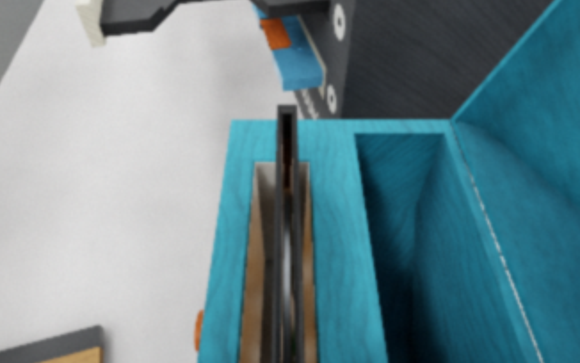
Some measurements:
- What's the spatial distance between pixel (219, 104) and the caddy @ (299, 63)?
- 12.6 cm
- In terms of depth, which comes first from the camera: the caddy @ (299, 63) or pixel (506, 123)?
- pixel (506, 123)
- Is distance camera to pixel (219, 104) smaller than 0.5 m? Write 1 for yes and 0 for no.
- 1
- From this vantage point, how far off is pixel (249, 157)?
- 18.8 cm
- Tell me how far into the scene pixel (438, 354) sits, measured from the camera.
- 20.6 cm
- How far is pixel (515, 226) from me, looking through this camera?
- 16.4 cm
